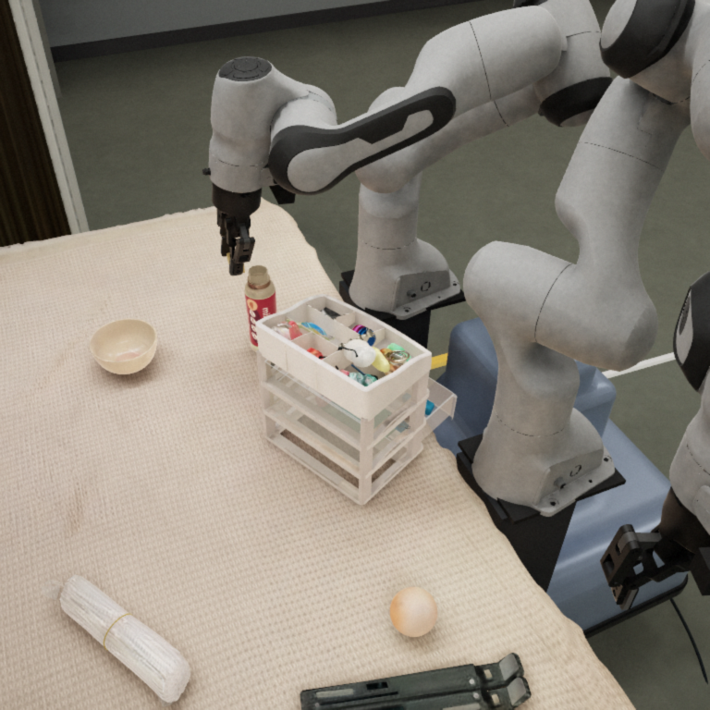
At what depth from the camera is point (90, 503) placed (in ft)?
3.83

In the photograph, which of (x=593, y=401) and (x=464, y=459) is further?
(x=593, y=401)

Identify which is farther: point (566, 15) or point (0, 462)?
point (0, 462)

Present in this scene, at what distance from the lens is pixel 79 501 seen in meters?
1.17

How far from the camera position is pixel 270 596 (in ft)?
3.46

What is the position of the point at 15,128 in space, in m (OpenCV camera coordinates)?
(-0.809, -0.538, 1.851)

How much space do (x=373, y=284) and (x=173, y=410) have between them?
0.45 m

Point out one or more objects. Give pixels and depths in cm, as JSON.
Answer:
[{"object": "beige bowl", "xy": [116, 345], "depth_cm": 141.0}, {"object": "white drawer organizer", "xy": [348, 428], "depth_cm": 109.0}]

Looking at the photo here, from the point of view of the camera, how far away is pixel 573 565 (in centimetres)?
148.8

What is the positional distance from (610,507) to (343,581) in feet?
2.52

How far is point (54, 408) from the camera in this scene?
4.303 ft

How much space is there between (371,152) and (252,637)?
0.66m

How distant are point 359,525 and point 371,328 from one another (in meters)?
0.29

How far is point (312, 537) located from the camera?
112.7 cm

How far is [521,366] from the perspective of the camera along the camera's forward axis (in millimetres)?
1034

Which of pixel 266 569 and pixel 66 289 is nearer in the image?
pixel 266 569

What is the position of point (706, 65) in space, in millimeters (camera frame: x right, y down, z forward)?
(324, -267, 716)

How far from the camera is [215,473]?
3.972ft
